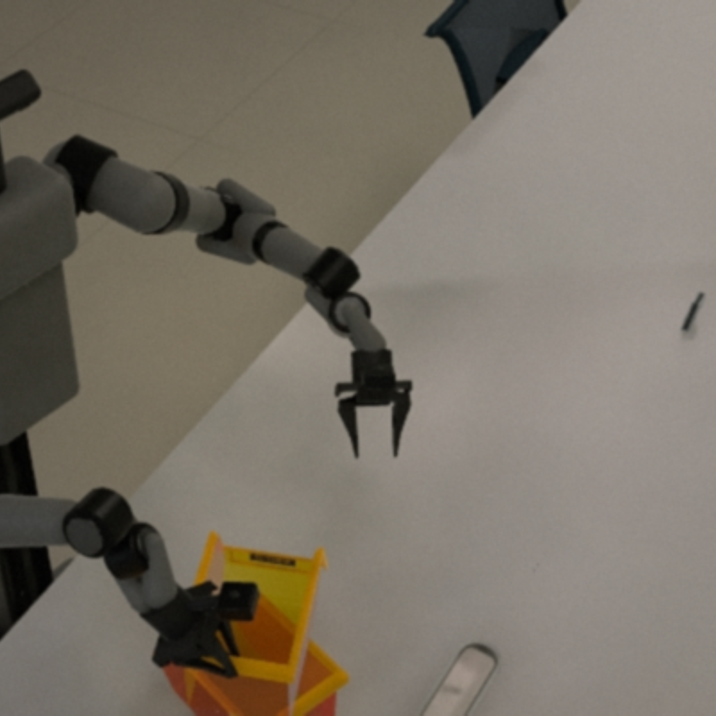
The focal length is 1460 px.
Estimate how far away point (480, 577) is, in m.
2.131
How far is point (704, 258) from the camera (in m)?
2.647
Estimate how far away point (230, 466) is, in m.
2.318
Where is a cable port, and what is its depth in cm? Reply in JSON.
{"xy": [468, 688], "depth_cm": 199.0}
